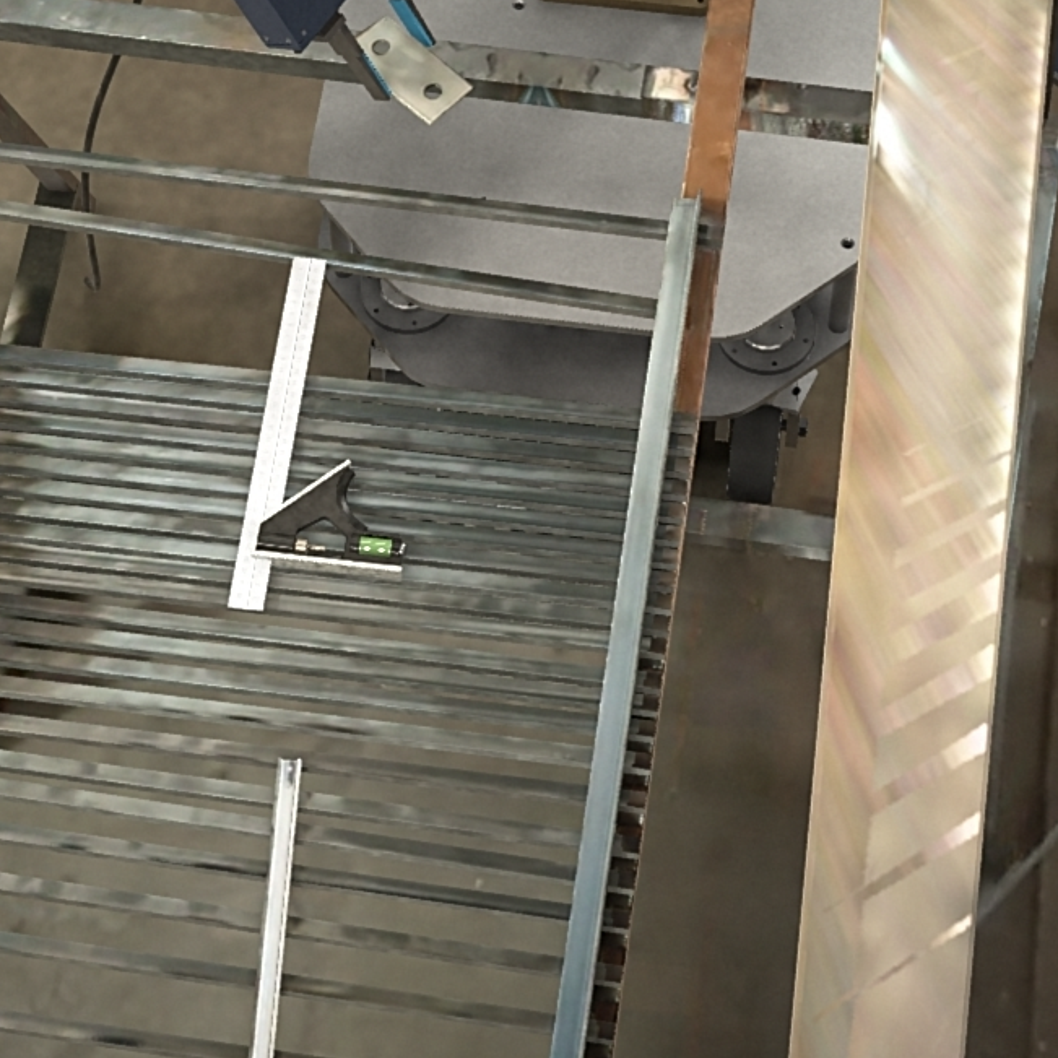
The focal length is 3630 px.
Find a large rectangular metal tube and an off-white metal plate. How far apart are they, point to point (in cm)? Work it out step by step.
Large rectangular metal tube: at (886, 699), depth: about 209.9 cm
Off-white metal plate: at (418, 72), depth: about 282.9 cm
Difference in the image plane: about 49.3 cm
Depth difference = 282.9 - 209.9 = 73.0 cm
Total distance = sqrt(difference in the image plane^2 + depth difference^2) = sqrt(49.3^2 + 73.0^2) = 88.1 cm
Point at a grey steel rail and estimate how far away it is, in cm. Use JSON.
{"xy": [574, 1052], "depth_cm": 243.4}
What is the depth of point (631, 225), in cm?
277.5
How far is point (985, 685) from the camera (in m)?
2.094
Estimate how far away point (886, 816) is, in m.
2.093
